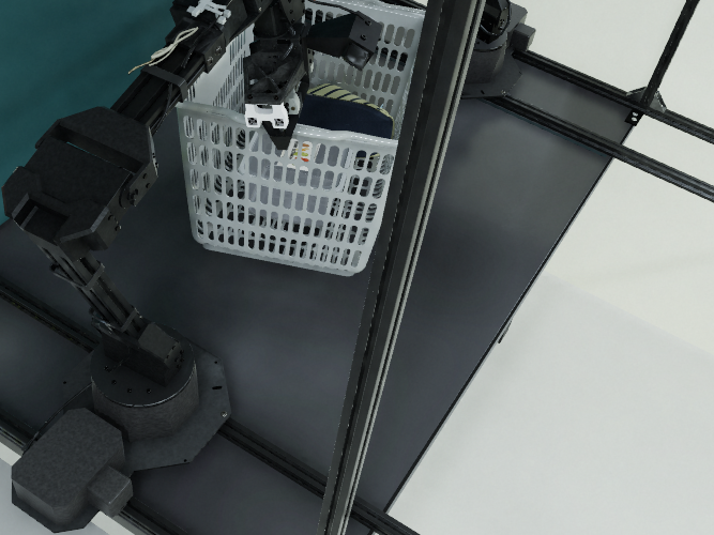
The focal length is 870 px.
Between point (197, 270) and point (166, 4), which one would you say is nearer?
point (197, 270)

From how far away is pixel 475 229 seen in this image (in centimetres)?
142.9

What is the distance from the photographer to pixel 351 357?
1229 millimetres

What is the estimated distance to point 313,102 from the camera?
4.652 feet

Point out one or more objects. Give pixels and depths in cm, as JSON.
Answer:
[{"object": "grey shopping basket", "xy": [217, 76], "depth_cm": 129.1}]

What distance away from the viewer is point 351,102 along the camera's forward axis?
1.40m

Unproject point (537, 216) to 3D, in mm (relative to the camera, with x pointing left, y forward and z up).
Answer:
(-303, 1468, 85)

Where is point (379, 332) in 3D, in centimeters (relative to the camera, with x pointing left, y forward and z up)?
(-1.4, 54.6, -4.0)

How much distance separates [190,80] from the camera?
2.715ft

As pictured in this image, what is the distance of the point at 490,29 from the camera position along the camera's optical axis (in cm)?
157.7

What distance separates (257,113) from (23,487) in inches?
19.19

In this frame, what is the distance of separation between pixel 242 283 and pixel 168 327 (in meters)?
0.22

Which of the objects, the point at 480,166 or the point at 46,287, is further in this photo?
the point at 480,166

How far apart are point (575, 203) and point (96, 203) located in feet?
3.19

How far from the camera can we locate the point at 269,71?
0.96 metres

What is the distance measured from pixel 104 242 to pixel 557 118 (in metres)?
1.08

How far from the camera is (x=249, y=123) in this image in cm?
95.7

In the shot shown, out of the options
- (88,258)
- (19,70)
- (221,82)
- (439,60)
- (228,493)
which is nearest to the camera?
(439,60)
